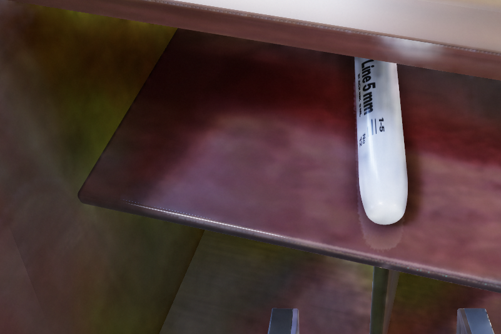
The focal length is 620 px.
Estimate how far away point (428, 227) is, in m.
0.23
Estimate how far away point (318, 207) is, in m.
0.23
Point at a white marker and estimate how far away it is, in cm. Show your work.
Position in the image: (388, 140)
Edges: (357, 141), (403, 139)
Size in pixels = √((403 - 357)² + (141 - 139)²) = 46 px
Physical size ≈ 1.7 cm
Depth = focal length · physical size / size in pixels = 620 · 1.7 / 46 = 22.9 cm
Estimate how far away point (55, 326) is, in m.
0.24
